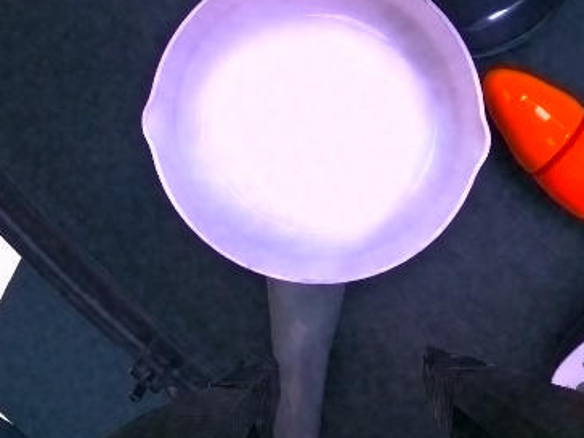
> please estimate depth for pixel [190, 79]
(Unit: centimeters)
About 17.8 centimeters.
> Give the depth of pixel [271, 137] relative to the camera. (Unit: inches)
About 7.4 inches.
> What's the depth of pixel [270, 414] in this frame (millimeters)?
About 123 millimeters.
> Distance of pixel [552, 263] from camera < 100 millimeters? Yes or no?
No.
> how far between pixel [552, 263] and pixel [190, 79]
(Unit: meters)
About 0.175 meters.
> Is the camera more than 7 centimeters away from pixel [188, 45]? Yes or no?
Yes.
